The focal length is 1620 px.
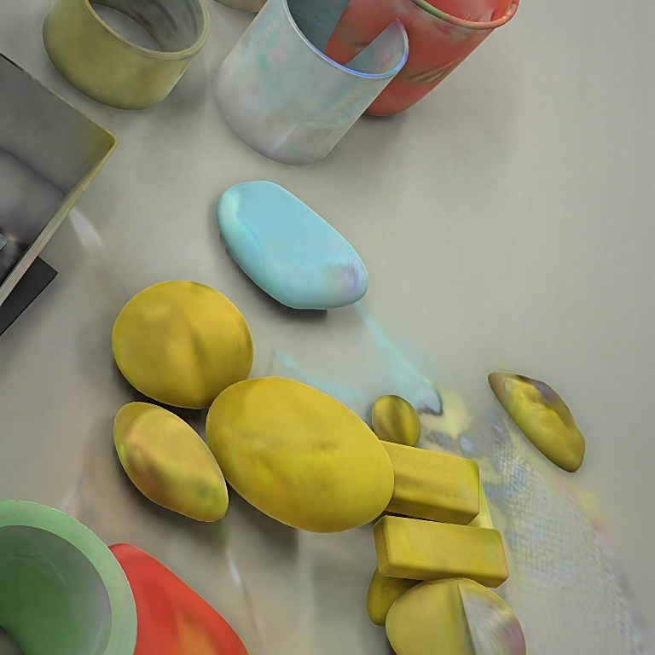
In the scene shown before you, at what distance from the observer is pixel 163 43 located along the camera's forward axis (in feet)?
3.543

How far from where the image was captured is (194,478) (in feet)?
2.823

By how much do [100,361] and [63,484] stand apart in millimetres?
87

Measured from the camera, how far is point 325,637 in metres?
0.899

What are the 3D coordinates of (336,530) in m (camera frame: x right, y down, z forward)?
(0.005, 0.109, 0.876)

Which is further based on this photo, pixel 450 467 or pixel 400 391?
pixel 400 391

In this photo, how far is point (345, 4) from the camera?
3.579 ft

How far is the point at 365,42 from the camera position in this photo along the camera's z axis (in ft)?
3.597

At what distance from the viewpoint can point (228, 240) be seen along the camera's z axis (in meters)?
1.008

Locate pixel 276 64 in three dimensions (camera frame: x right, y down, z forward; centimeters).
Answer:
(-3.2, -16.7, 103.2)

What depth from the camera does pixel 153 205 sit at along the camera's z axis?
1005 mm

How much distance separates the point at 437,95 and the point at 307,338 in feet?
0.947

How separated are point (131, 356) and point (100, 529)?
99 millimetres

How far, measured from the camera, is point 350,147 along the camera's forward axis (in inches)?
44.55

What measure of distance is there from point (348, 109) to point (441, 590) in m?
0.328

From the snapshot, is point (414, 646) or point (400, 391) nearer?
point (414, 646)

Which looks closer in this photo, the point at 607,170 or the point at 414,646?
the point at 414,646
